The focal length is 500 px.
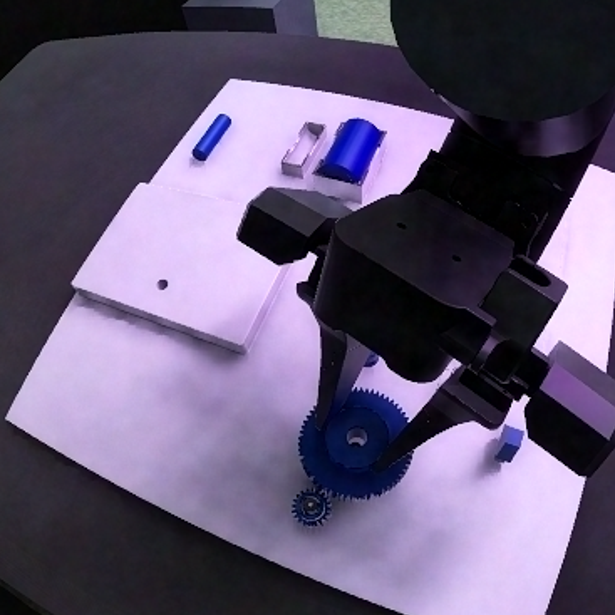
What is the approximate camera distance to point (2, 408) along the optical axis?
32.1 cm

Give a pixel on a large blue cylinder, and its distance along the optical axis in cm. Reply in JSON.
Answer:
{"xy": [356, 153], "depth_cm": 35.6}

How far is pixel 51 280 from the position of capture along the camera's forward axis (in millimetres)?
375

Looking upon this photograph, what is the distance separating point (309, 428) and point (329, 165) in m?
0.193

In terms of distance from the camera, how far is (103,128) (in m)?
0.468

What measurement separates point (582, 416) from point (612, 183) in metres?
0.309

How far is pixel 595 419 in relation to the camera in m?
0.156

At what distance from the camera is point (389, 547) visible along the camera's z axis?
253mm

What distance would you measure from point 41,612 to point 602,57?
4.637 ft

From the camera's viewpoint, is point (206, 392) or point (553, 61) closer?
point (553, 61)

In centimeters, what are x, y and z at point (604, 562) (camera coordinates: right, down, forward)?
(18.5, 14.9, 23.7)

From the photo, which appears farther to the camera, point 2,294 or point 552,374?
point 2,294

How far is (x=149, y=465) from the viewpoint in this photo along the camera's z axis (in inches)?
11.29

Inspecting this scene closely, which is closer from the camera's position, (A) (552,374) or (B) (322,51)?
(A) (552,374)

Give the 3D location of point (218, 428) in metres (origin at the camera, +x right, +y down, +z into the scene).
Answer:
(-0.055, 0.074, 0.296)

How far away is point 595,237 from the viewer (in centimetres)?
34.3

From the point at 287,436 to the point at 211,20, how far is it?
59.0 centimetres

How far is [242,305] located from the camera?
1.053 feet
